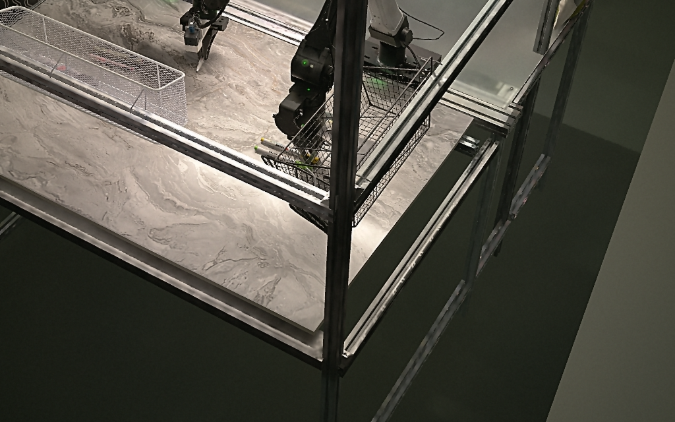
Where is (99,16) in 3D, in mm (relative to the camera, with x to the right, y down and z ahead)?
(-589, -481, 2533)

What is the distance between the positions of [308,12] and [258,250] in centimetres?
78.8

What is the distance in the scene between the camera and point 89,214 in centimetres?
209.2

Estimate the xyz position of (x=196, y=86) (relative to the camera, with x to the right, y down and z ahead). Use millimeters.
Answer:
(-328, -288, 2370)

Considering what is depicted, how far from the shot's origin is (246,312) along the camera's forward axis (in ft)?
6.435

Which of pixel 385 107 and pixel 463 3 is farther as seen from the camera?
pixel 463 3

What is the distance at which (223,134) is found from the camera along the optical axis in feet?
7.434

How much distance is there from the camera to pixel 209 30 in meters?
2.365

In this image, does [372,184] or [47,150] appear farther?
[47,150]

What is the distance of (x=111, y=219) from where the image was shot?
82.11 inches

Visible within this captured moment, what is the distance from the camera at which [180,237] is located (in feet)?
6.756

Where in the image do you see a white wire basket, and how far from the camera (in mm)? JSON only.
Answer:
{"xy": [60, 50], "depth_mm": 1770}

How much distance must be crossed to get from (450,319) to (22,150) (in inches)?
46.59

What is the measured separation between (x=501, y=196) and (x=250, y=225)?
1015mm

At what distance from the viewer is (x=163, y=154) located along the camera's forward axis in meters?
2.216

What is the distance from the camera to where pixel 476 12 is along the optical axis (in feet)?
8.502

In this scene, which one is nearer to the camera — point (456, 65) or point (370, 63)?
point (456, 65)

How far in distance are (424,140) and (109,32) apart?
0.829 meters

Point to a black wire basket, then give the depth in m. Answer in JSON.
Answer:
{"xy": [410, 83], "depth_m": 1.736}
